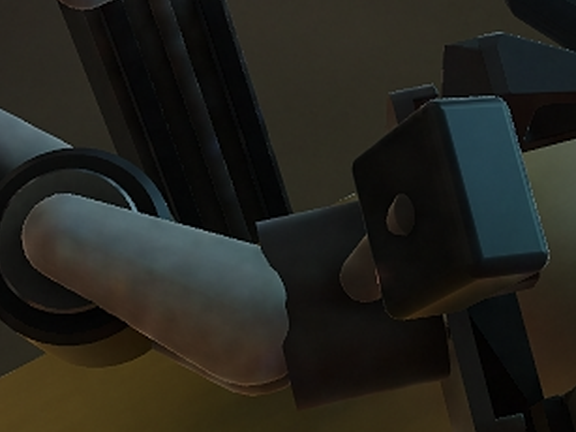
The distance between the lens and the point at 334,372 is 15.0 inches.
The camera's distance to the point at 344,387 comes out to 15.2 inches.
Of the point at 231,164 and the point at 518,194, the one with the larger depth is the point at 231,164.
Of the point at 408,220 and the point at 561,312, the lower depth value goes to the point at 408,220.
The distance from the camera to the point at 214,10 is 38.2 inches.
